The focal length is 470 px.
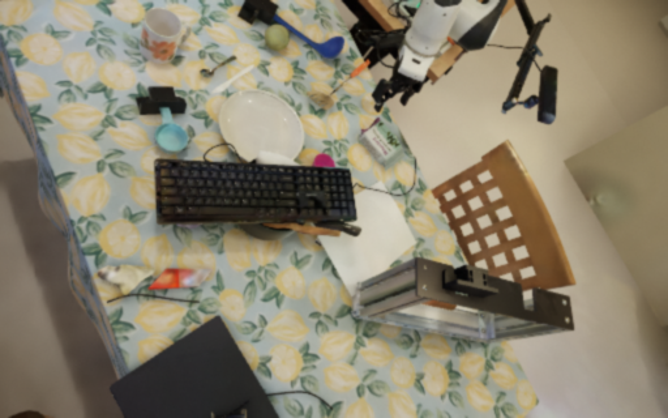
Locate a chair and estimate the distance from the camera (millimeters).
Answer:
(529, 208), 1295 millimeters

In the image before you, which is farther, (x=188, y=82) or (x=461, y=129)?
(x=461, y=129)

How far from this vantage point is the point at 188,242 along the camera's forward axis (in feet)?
3.266

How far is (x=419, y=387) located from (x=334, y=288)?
0.313m

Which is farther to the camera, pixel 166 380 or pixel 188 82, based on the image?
pixel 188 82

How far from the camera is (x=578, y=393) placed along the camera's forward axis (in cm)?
238.3

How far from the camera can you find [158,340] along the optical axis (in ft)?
2.954

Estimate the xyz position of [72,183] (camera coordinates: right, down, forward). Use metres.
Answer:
(-0.522, -0.051, 0.933)

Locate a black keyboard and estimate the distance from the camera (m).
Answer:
(305,199), 1.047 m

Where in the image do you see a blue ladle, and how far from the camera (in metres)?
[330, 51], 1.387 metres

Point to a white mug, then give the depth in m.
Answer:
(158,24), 1.103 m

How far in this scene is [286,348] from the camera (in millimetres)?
1008

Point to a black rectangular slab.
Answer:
(213, 372)

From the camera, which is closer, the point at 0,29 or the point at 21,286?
the point at 0,29

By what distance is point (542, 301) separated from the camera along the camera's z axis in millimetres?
1026

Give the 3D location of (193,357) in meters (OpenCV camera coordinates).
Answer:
(-0.270, 0.285, 0.901)

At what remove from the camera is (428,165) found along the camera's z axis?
2.496 meters

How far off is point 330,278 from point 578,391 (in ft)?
6.381

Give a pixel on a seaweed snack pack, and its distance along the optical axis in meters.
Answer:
(384, 149), 1.296 meters

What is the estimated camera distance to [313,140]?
4.089ft

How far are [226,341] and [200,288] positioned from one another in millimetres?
124

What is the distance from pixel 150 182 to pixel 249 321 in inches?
14.45

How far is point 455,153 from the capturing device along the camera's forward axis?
8.625 feet
